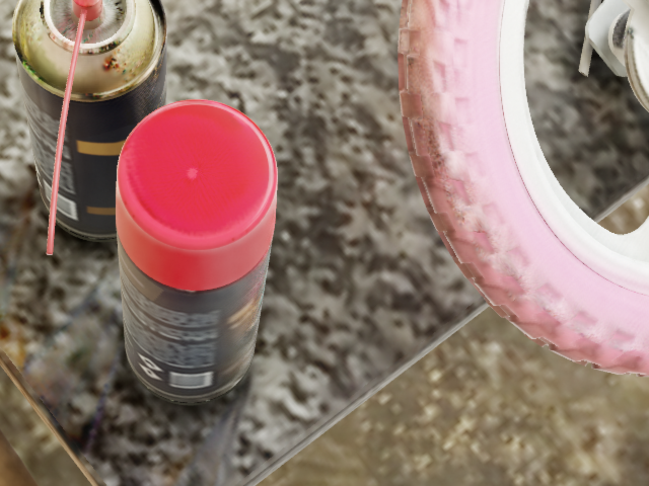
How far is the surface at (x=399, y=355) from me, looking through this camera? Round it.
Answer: About 33 inches
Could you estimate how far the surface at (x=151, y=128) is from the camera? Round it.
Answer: About 25 inches
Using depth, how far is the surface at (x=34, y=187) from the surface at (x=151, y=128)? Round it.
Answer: About 9 inches
